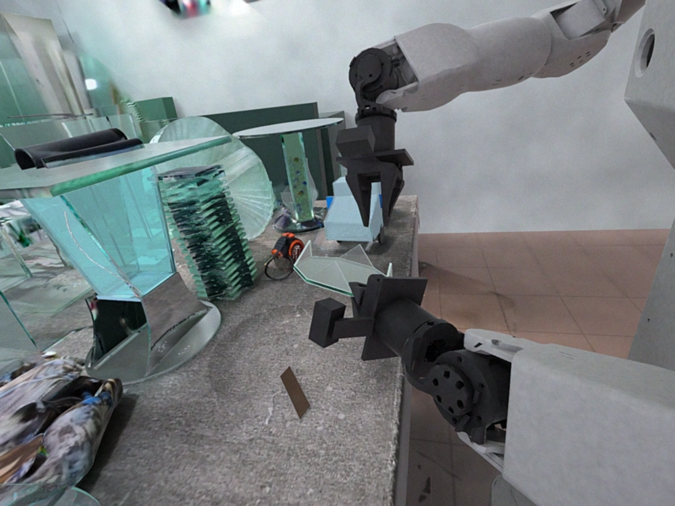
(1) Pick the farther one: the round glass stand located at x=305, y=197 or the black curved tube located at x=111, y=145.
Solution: The round glass stand is the more distant one.
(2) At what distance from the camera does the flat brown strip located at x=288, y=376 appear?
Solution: The camera is 438 millimetres from the flat brown strip located at x=288, y=376.
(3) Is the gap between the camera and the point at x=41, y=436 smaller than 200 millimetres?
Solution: No.
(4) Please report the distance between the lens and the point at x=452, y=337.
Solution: The camera is 335 millimetres from the point at x=452, y=337.
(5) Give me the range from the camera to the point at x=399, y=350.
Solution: Its depth is about 335 millimetres.
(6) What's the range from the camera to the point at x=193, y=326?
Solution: It's about 557 millimetres away.
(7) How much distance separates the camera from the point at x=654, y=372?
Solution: About 207 millimetres.
